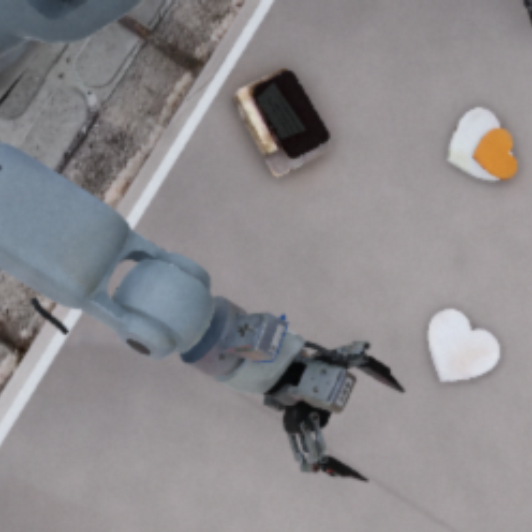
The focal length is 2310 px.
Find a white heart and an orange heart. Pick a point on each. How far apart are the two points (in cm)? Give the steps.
White heart: at (477, 355), depth ≈ 263.9 cm
Orange heart: at (492, 144), depth ≈ 268.7 cm
Gap in the image plane ≈ 24.5 cm
Depth gap = 268.7 − 263.9 = 4.8 cm
Total distance = √(gap in the image plane² + depth gap²) = √(24.5² + 4.8²) = 25.0 cm
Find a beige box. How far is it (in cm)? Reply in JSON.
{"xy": [256, 129], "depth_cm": 255.7}
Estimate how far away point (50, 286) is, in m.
2.193
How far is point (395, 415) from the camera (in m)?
2.593
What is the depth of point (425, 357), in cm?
262.0
